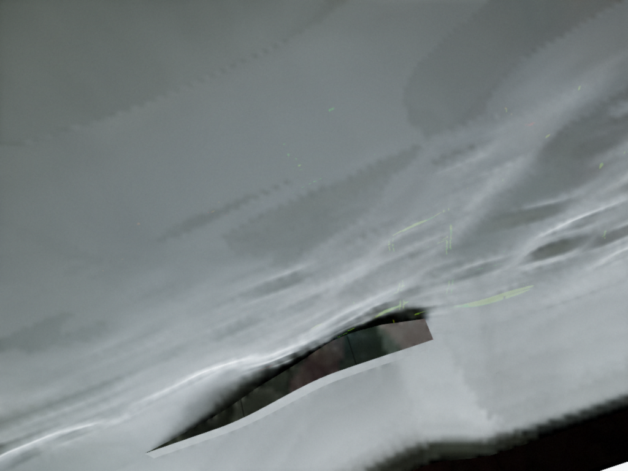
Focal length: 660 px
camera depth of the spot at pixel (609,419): 1.65 metres
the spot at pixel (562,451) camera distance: 1.64 metres
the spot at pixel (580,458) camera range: 1.62 metres
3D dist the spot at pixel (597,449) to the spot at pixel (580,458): 0.05 metres
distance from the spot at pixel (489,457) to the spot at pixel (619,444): 0.31 metres
